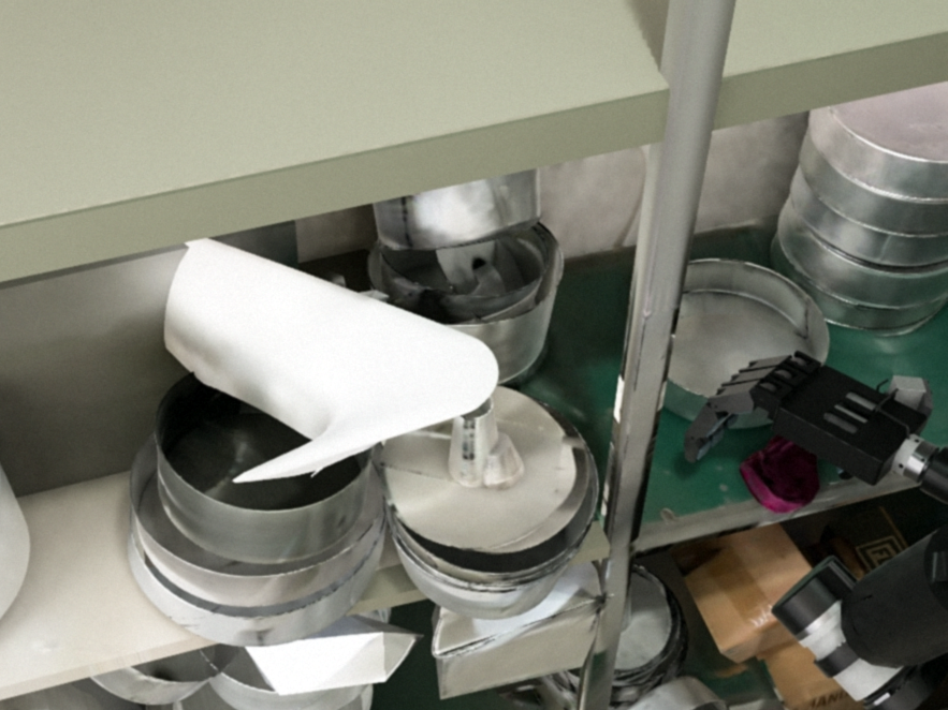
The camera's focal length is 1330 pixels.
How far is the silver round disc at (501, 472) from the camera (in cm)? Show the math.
True size ≈ 20.6 cm
Endpoints: (402, 521), (578, 435)
Apparent size = √((578 − 402)² + (521 − 435)²) = 196 px
Distance from the camera = focal length × true size / apparent size = 1330 × 20.6 / 196 = 139.8 cm
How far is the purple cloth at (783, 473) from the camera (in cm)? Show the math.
True size ≈ 8.7 cm
Endpoints: (763, 449), (808, 504)
Apparent size = √((808 − 763)² + (504 − 449)²) = 71 px
Distance from the camera = focal length × true size / apparent size = 1330 × 8.7 / 71 = 163.0 cm
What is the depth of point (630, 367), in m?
1.265
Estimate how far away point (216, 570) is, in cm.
138.5
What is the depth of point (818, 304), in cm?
171.2
